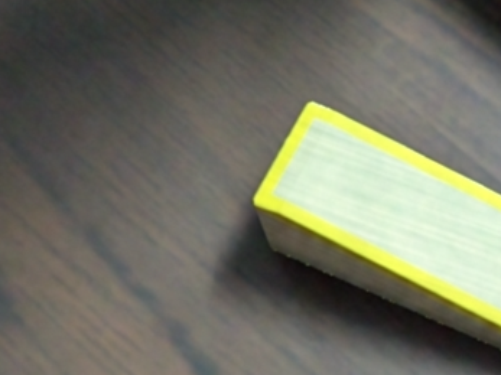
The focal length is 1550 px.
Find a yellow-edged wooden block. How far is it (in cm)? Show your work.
Location: (477, 267)
Opposite edges: (416, 312), (480, 184)
Span in pixels = sqrt((480 - 416)^2 + (312 - 184)^2) = 143 px
Real span ≈ 3.8 cm
Depth = focal length * real span / span in pixels = 1550 * 3.8 / 143 = 41.2 cm
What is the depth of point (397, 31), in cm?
44.1
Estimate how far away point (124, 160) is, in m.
0.427
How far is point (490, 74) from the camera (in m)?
0.434
